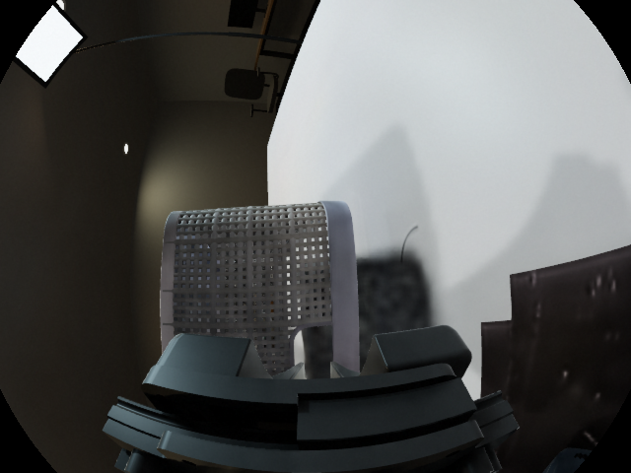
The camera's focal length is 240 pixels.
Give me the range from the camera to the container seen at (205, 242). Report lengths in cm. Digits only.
14.0
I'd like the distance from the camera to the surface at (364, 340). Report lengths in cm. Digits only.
23.5
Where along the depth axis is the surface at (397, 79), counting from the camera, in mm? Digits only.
170
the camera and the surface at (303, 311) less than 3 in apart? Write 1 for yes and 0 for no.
0
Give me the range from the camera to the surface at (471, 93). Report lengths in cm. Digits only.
10.7
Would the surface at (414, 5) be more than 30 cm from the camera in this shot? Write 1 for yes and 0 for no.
0
